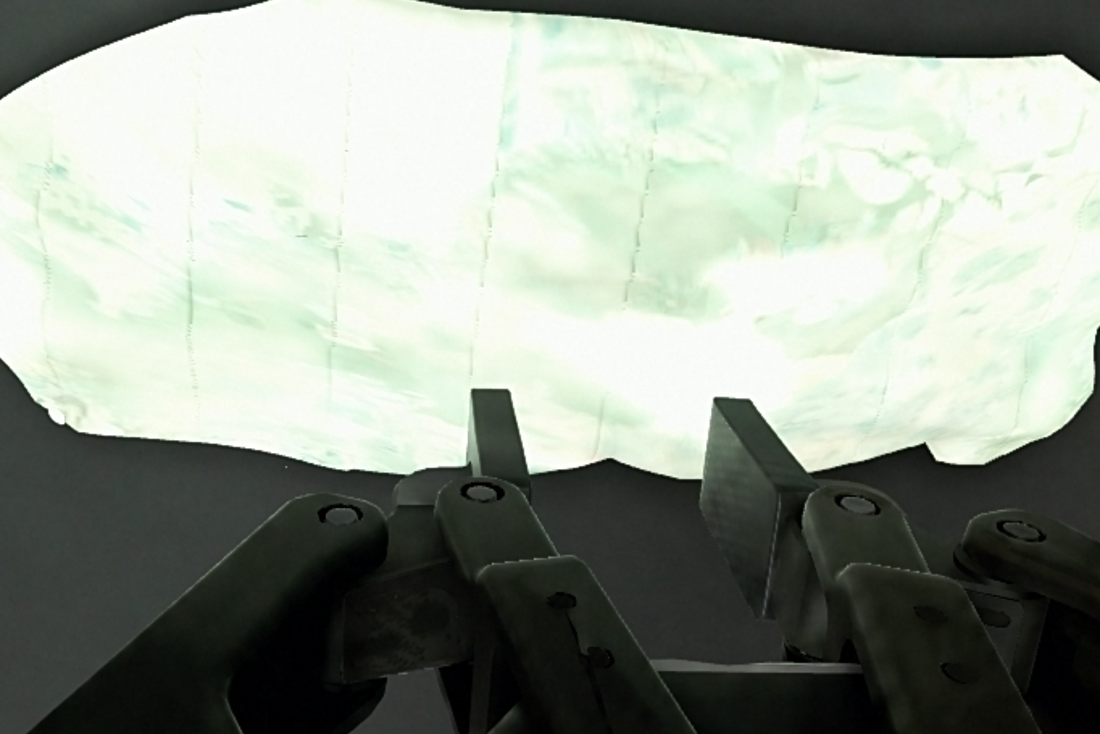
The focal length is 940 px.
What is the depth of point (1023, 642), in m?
0.12
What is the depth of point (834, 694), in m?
0.09
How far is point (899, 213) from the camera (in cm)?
23.1
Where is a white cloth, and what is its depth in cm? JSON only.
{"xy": [344, 113], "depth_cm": 22.5}
